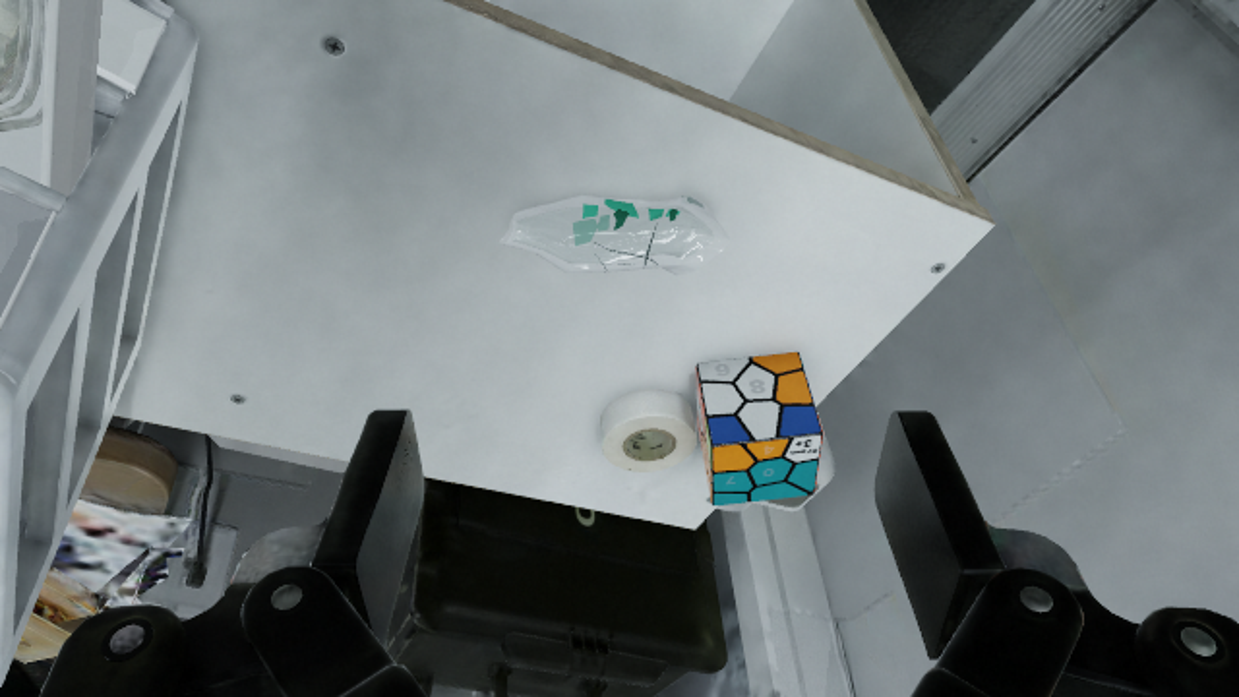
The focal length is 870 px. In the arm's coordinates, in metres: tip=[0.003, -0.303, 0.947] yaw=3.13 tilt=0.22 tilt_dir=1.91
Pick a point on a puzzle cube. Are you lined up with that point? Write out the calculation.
Puzzle cube: pixel (763, 397)
Where the gripper would land: above the picture
Gap right in the picture ≈ 0.083 m
Gap up in the picture ≈ -0.221 m
Picture right, in the arm's axes = (cos(yaw), sin(yaw)) = (cos(3.13), sin(3.13)) = (-1.000, 0.012)
Picture up, in the arm's axes = (-sin(yaw), cos(yaw)) = (-0.012, -1.000)
Move = gap right × picture right + gap up × picture up = 0.083 × (-1.000, 0.012) + (-0.221) × (-0.012, -1.000) = (-0.080, 0.222) m
Goal = tip + move = (0.003, -0.303) + (-0.080, 0.222) = (-0.077, -0.081) m
Length of the move = √((-0.080)² + 0.222²) = 0.236 m
Lined up (within 0.02 m)? 0.236 ≥ 0.02, so no
